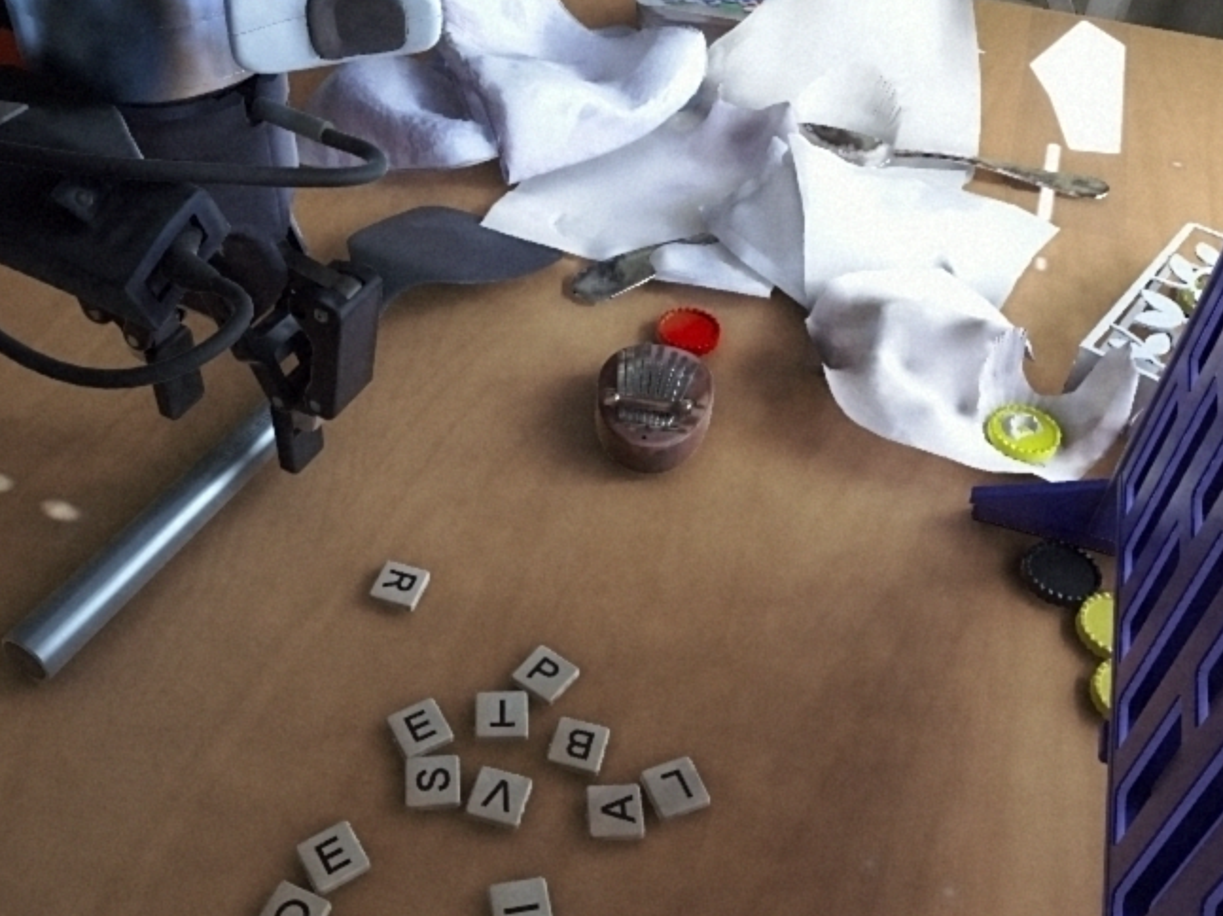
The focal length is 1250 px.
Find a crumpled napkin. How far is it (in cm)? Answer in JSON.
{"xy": [939, 362], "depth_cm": 56.5}
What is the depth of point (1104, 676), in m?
0.470
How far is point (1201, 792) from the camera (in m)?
0.315
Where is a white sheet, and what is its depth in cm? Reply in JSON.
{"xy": [841, 229], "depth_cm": 62.9}
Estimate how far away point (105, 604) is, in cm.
46.2
